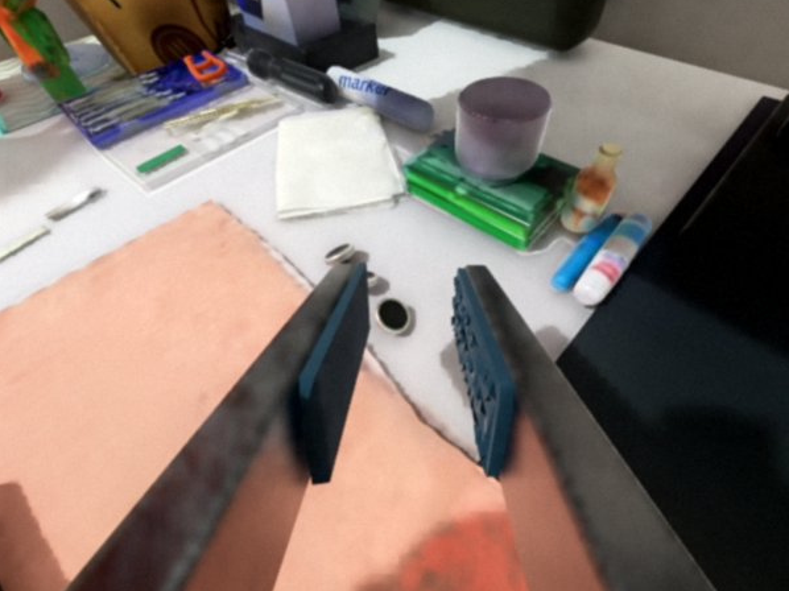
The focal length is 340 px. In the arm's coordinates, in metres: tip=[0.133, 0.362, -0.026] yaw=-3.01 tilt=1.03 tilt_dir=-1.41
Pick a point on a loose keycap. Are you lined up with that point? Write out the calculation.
Loose keycap: at (391, 318)
Spot straight below the gripper: (417, 372)
Gap right in the picture ≈ -0.010 m
Gap up in the picture ≈ 0.022 m
Picture right, in the arm's axes = (cos(yaw), sin(yaw)) = (cos(-3.01), sin(-3.01)) = (-0.991, -0.131)
Picture up, in the arm's axes = (-sin(yaw), cos(yaw)) = (0.131, -0.991)
Move = gap right × picture right + gap up × picture up = -0.010 × (-0.991, -0.131) + 0.022 × (0.131, -0.991) = (0.013, -0.020) m
Target = tip + move = (0.133, 0.362) + (0.013, -0.020) = (0.146, 0.342) m
Length of the move = √(0.013² + (-0.020)²) = 0.024 m
Lined up (within 0.02 m)? 0.024 ≥ 0.02, so no
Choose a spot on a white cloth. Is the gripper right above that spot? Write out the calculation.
White cloth: at (341, 149)
Spot straight below the gripper: (417, 372)
Gap right in the picture ≈ -0.050 m
Gap up in the picture ≈ 0.155 m
Picture right, in the arm's axes = (cos(yaw), sin(yaw)) = (cos(-3.01), sin(-3.01)) = (-0.991, -0.131)
Picture up, in the arm's axes = (-sin(yaw), cos(yaw)) = (0.131, -0.991)
Move = gap right × picture right + gap up × picture up = -0.050 × (-0.991, -0.131) + 0.155 × (0.131, -0.991) = (0.070, -0.147) m
Target = tip + move = (0.133, 0.362) + (0.070, -0.147) = (0.203, 0.215) m
Length of the move = √(0.070² + (-0.147)²) = 0.163 m
Lined up (within 0.02 m)? 0.163 ≥ 0.02, so no
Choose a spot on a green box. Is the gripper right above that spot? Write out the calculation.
Green box: at (432, 176)
Spot straight below the gripper: (417, 372)
Gap right in the picture ≈ 0.009 m
Gap up in the picture ≈ 0.103 m
Picture right, in the arm's axes = (cos(yaw), sin(yaw)) = (cos(-3.01), sin(-3.01)) = (-0.991, -0.131)
Picture up, in the arm's axes = (-sin(yaw), cos(yaw)) = (0.131, -0.991)
Move = gap right × picture right + gap up × picture up = 0.009 × (-0.991, -0.131) + 0.103 × (0.131, -0.991) = (0.005, -0.103) m
Target = tip + move = (0.133, 0.362) + (0.005, -0.103) = (0.138, 0.259) m
Length of the move = √(0.005² + (-0.103)²) = 0.103 m
Lined up (within 0.02 m)? 0.103 ≥ 0.02, so no
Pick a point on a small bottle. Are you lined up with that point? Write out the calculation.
Small bottle: at (585, 211)
Spot straight below the gripper: (417, 372)
Gap right in the picture ≈ 0.083 m
Gap up in the picture ≈ 0.078 m
Picture right, in the arm's axes = (cos(yaw), sin(yaw)) = (cos(-3.01), sin(-3.01)) = (-0.991, -0.131)
Picture up, in the arm's axes = (-sin(yaw), cos(yaw)) = (0.131, -0.991)
Move = gap right × picture right + gap up × picture up = 0.083 × (-0.991, -0.131) + 0.078 × (0.131, -0.991) = (-0.072, -0.088) m
Target = tip + move = (0.133, 0.362) + (-0.072, -0.088) = (0.061, 0.274) m
Length of the move = √((-0.072)² + (-0.088)²) = 0.114 m
Lined up (within 0.02 m)? 0.114 ≥ 0.02, so no
